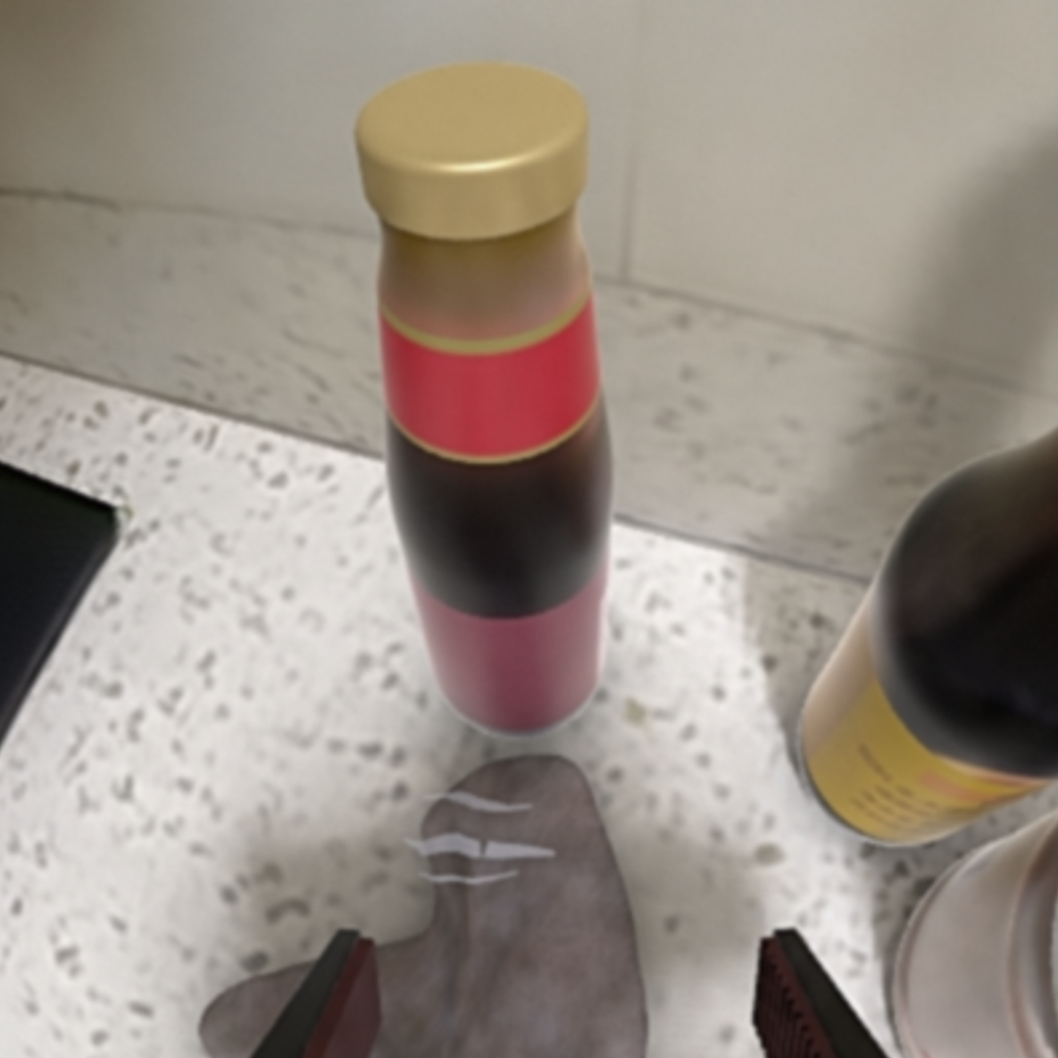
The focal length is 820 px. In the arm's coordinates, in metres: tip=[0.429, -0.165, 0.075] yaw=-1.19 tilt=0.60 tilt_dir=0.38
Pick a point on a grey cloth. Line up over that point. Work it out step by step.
Grey cloth: pixel (531, 995)
Spot straight below the gripper: (564, 973)
Error right in the picture ≈ -0.008 m
Error up in the picture ≈ -0.006 m
Picture right, in the arm's axes = (cos(yaw), sin(yaw)) = (cos(-1.19), sin(-1.19)) = (0.372, -0.928)
Picture up, in the arm's axes = (-sin(yaw), cos(yaw)) = (0.928, 0.372)
Move = error right × picture right + error up × picture up = -0.008 × (0.372, -0.928) + (-0.006) × (0.928, 0.372) = (-0.009, 0.005) m
New position = tip + move = (0.429, -0.165) + (-0.009, 0.005) = (0.420, -0.160) m
Length of the move = √((-0.009)² + 0.005²) = 0.010 m
Lined up before the move (within 0.02 m)? 0.010 < 0.02, so yes
